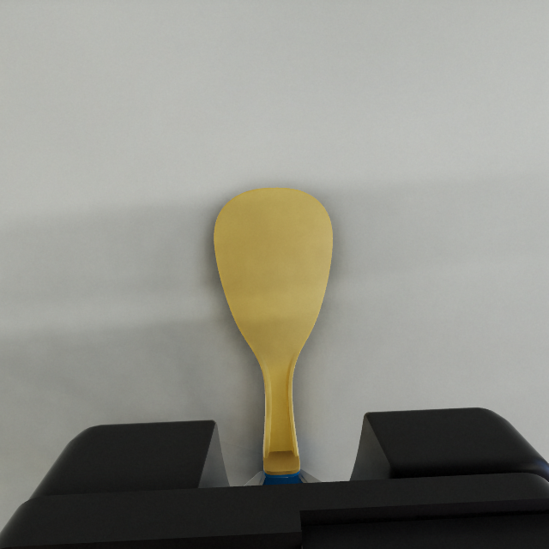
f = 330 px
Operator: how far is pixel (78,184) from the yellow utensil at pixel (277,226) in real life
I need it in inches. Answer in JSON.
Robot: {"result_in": 2.8}
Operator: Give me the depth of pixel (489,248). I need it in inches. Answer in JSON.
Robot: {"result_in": 5.0}
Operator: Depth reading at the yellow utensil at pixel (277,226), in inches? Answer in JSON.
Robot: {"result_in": 4.4}
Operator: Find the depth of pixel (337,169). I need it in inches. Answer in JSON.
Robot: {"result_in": 4.7}
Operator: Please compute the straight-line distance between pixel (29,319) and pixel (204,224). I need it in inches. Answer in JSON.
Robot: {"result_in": 3.0}
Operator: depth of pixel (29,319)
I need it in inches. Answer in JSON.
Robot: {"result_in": 4.9}
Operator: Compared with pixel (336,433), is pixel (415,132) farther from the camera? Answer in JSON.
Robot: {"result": false}
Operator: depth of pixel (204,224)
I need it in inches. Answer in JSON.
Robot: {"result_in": 4.7}
